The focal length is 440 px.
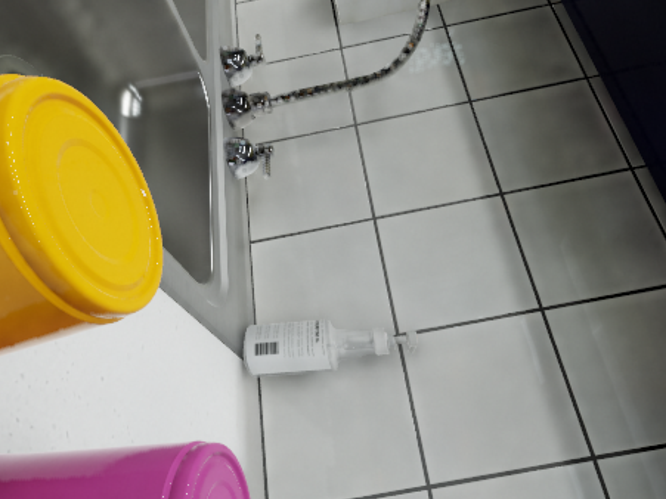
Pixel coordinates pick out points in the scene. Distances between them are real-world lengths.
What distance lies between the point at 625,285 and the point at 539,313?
4.93 inches

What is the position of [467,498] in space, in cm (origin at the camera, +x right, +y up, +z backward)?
(16.4, -30.4, -46.0)

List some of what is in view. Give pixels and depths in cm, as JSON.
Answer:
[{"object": "clear soap pump bottle", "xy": [316, 335], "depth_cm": 54.5}]

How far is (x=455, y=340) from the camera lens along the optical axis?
22.61 inches

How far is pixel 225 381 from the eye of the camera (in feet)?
1.578

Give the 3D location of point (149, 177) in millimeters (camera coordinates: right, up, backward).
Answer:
(-234, 74, -642)

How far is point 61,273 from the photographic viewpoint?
0.098m

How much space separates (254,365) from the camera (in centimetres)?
53.8

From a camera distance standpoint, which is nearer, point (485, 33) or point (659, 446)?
point (659, 446)

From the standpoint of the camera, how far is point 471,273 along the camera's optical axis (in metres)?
0.627

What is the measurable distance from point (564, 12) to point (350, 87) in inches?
18.31

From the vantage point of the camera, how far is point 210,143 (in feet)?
2.191

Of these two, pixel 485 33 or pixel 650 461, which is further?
pixel 485 33

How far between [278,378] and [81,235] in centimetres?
51.6

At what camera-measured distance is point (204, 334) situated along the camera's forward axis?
0.461m

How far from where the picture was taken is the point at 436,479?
0.479m

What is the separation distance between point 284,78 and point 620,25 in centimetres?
56.7
